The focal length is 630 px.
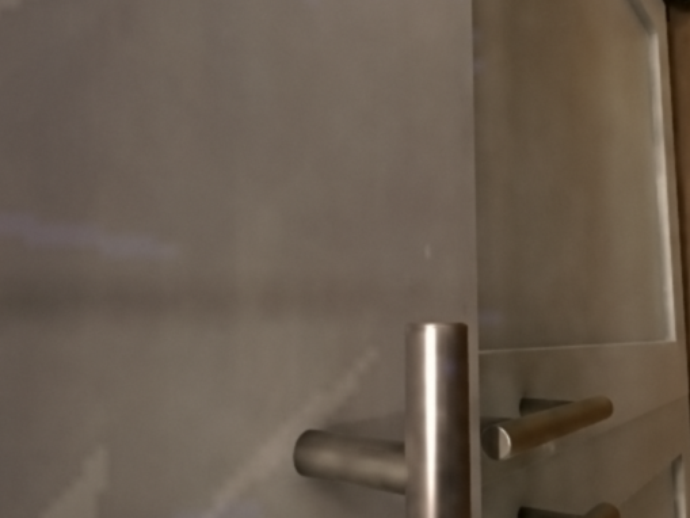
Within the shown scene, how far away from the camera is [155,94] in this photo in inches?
4.24

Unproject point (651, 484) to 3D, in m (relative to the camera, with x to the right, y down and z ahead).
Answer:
(0.275, 0.202, 0.558)

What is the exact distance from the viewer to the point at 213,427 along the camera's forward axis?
114 mm

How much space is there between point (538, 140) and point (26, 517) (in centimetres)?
35.3

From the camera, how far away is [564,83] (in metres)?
0.43

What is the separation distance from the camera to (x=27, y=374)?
0.09 metres

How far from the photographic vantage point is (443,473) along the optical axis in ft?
0.36

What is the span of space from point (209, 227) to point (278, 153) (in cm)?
2.5

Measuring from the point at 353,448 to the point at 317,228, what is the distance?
0.05 metres

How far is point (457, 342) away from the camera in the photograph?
112 mm

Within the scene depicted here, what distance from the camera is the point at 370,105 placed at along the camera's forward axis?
15.9 cm

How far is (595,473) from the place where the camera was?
401 mm

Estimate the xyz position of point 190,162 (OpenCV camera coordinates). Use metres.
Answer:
(-0.028, -0.018, 0.113)

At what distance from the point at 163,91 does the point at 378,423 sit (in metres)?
0.09

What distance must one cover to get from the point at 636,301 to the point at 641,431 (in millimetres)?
115

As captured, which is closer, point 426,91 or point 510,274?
point 426,91

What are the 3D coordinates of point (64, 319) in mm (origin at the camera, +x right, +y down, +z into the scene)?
(-41, 9, 93)

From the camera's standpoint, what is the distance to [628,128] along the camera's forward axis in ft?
1.88

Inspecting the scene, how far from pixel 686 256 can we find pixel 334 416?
0.79m
